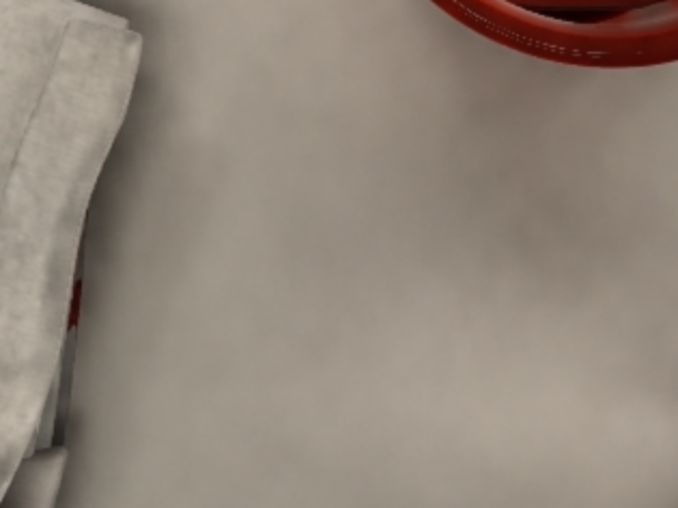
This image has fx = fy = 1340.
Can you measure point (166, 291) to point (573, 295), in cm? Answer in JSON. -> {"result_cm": 9.4}
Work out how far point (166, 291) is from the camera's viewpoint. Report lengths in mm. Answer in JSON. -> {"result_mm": 310}
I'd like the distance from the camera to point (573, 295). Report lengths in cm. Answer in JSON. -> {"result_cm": 30.8}
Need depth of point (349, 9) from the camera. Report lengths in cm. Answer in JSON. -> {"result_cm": 29.9}
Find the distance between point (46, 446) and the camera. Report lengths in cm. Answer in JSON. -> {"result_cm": 30.9}
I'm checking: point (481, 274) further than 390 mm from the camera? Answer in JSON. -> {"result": false}
